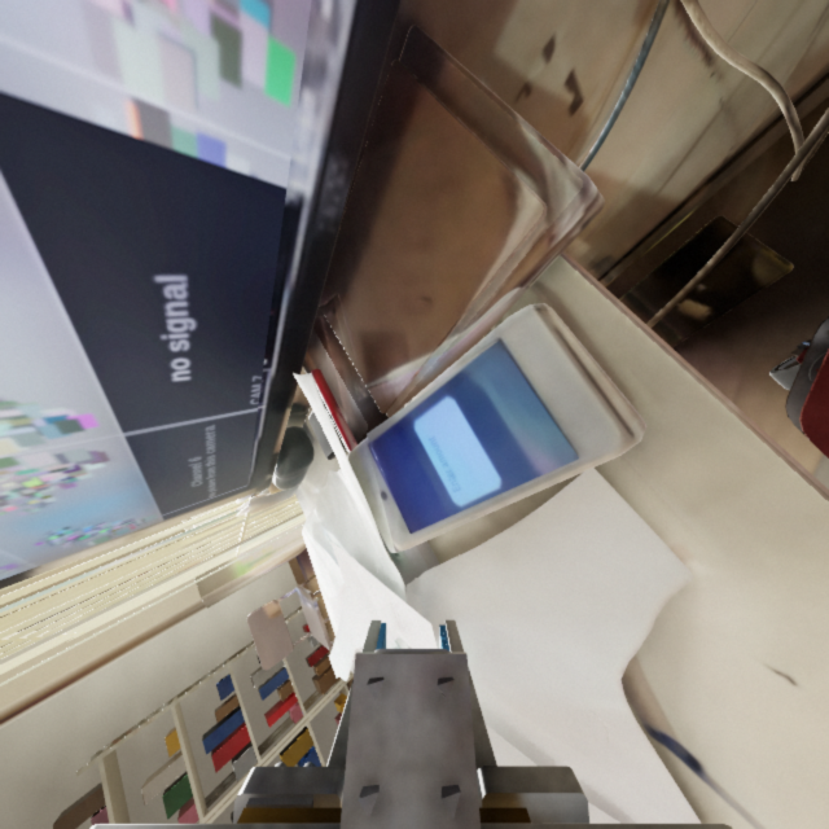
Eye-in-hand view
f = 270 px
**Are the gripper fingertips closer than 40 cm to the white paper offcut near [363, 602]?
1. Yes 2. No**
1. Yes

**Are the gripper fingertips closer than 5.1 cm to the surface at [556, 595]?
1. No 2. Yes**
1. No

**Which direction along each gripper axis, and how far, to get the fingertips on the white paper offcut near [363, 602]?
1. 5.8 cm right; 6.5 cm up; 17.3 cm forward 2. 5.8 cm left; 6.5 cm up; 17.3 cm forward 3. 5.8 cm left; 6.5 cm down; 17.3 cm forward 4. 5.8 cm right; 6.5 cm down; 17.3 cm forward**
3. 5.8 cm left; 6.5 cm down; 17.3 cm forward

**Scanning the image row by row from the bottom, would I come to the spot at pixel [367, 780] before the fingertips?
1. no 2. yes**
2. yes

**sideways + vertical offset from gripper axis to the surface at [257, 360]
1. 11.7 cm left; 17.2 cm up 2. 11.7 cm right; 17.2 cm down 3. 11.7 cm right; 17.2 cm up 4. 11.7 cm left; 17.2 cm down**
1. 11.7 cm left; 17.2 cm up

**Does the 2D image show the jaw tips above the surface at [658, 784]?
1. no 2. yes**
2. yes

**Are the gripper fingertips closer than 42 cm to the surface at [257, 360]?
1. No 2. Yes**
2. Yes

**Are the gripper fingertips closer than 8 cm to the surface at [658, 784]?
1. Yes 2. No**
2. No

